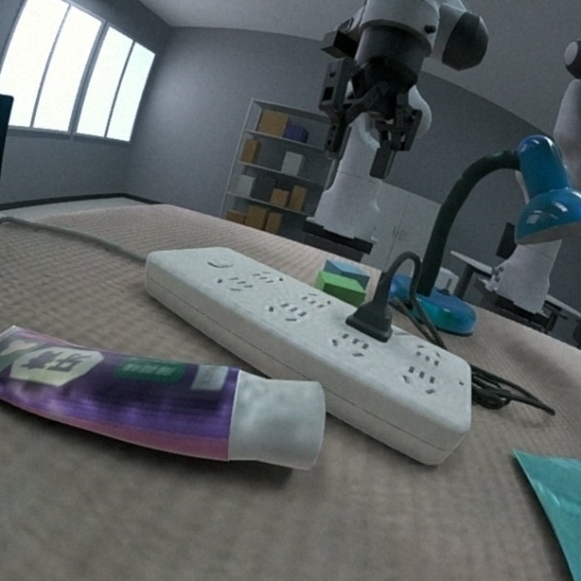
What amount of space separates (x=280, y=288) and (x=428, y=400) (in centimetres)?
12.3

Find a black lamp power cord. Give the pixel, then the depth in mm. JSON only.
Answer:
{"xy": [485, 389], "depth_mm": 194}

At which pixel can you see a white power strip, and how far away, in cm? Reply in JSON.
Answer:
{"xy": [303, 343], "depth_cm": 15.1}

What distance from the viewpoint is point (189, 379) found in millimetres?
96

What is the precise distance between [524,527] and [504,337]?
37.1 cm

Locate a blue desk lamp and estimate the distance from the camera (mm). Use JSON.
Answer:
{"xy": [544, 182], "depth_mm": 235}

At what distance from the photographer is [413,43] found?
0.241m

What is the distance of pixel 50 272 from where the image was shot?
0.191 meters

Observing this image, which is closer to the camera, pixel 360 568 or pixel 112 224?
pixel 360 568

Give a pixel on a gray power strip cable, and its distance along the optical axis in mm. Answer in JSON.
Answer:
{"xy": [137, 257], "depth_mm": 258}

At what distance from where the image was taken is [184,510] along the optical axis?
3.16 inches

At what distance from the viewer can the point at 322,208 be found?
0.741 meters

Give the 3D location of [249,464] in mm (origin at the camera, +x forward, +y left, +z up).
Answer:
(108, 16, -67)

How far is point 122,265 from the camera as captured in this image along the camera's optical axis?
24.5cm

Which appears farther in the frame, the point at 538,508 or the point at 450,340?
the point at 450,340

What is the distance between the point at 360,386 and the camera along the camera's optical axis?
0.136 metres

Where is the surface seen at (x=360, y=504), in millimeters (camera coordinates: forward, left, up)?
(100, -27, -83)

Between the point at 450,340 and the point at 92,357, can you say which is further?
the point at 450,340

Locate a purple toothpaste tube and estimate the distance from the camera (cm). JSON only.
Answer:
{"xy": [182, 424], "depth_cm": 8.7}

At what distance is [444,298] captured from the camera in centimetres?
37.3

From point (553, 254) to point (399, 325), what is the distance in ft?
1.975

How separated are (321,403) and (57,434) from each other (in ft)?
0.322
